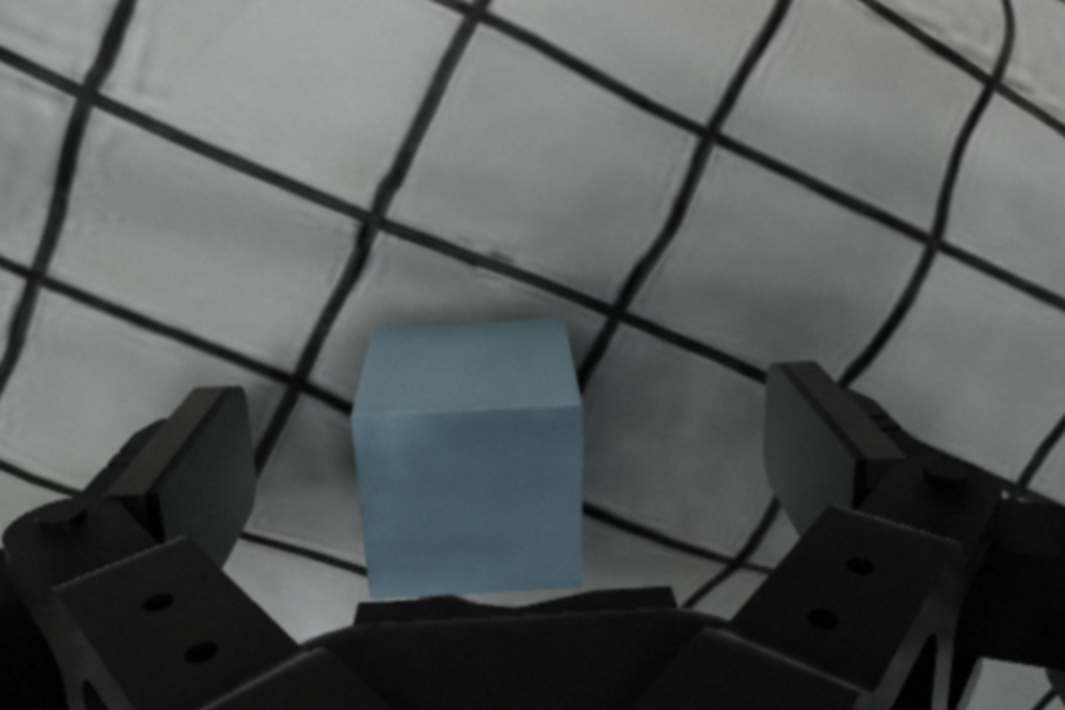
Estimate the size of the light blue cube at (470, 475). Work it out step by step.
True span ≈ 4.5 cm
Opposite edges: (461, 325), (477, 592)
Apparent span = √((477 - 461)² + (592 - 325)²) = 267 px
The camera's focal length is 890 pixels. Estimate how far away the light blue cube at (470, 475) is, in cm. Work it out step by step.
Distance from the camera = focal length · true span / apparent span = 890 · 4.5 / 267 = 15.0 cm
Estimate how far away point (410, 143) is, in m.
0.146
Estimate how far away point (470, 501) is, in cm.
13.9
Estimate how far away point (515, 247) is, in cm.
15.6
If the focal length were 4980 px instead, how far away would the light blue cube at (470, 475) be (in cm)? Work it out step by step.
Distance from the camera = focal length · true span / apparent span = 4980 · 4.5 / 267 = 83.9 cm
